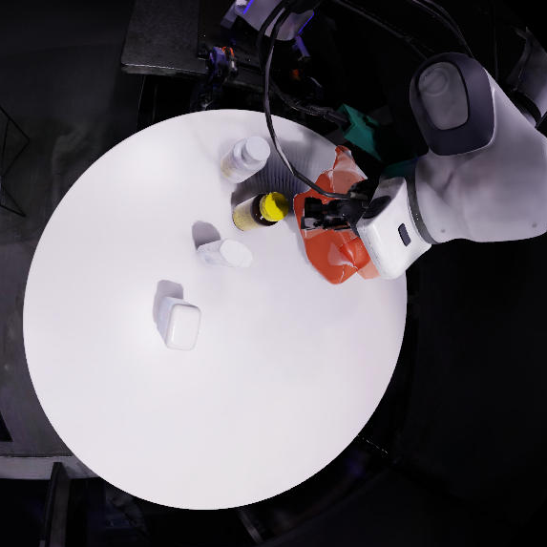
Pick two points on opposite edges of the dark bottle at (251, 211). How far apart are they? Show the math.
Real size ≈ 4.6 cm
Opposite edges: (247, 200), (258, 229)
Size in the image = √((258 − 247)² + (229 − 200)²) = 31 px
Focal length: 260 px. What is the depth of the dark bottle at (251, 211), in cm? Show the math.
Depth = focal length × real size ÷ size in the image = 260 × 4.6 ÷ 31 = 38.6 cm
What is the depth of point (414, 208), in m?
0.19
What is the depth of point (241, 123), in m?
0.44
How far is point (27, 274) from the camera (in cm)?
110.2
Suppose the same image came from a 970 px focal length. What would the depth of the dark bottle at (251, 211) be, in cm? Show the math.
Depth = focal length × real size ÷ size in the image = 970 × 4.6 ÷ 31 = 143.9 cm
